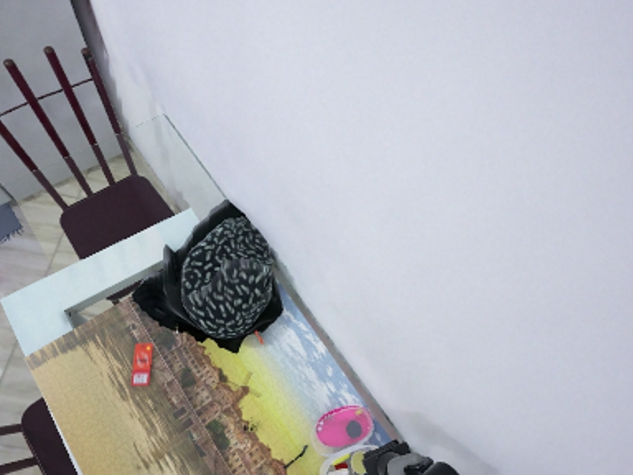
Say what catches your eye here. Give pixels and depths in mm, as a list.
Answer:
- red needle pack [142, 380]: 932 mm
- black garment [168, 287]: 945 mm

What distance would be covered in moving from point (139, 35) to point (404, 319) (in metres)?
0.95

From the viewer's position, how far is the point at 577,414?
1.625 ft

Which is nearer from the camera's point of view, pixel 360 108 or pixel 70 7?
pixel 360 108

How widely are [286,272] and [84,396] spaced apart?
1.783ft

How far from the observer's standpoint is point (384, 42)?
43.0 centimetres

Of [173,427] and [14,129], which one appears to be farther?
[14,129]

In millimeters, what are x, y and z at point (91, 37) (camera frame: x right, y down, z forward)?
(-835, -743, 1495)

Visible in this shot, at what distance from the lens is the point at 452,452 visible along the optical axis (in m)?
0.83

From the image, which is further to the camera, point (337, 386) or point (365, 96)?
point (337, 386)

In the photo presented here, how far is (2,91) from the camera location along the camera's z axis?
4.287 ft

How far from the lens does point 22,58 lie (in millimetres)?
1264

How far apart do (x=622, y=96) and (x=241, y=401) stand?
912 millimetres

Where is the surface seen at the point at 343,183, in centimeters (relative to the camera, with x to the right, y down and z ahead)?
(4.0, -8.1, 63.5)

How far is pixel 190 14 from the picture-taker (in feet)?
2.46

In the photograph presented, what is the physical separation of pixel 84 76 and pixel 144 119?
0.851ft

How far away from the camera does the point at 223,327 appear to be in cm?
90.1

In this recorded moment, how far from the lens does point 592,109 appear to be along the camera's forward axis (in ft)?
1.03
